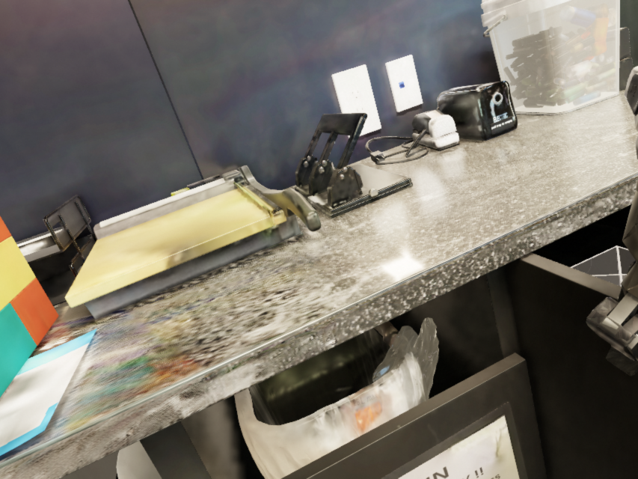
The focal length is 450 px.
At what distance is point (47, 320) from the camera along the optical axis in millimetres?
647

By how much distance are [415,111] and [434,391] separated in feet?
2.124

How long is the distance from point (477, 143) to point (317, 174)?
1.090 ft

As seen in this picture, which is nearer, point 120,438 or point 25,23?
point 120,438

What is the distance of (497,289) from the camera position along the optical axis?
53.4cm

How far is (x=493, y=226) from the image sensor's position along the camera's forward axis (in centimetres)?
49.9

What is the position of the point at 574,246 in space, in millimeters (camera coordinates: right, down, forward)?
(665, 18, 1135)

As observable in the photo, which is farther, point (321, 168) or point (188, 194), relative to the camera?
point (188, 194)

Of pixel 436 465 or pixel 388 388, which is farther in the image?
pixel 388 388

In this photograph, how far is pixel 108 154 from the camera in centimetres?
91.3

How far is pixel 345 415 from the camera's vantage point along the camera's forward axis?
0.576m

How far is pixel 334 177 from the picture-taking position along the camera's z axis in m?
0.702

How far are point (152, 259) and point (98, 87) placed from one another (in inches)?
18.10

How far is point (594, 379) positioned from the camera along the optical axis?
44.7 cm

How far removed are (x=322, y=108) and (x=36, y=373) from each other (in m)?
0.744

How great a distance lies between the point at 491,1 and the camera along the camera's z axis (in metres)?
0.929

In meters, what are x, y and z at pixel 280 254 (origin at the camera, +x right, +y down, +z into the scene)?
(-0.054, 0.022, 0.634)

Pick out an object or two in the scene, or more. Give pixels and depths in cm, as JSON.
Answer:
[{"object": "yellow giant brick", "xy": [2, 266], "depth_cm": 59.1}, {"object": "black electric sharpener", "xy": [495, 110], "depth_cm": 84.7}, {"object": "small white charger", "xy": [438, 126], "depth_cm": 89.1}]
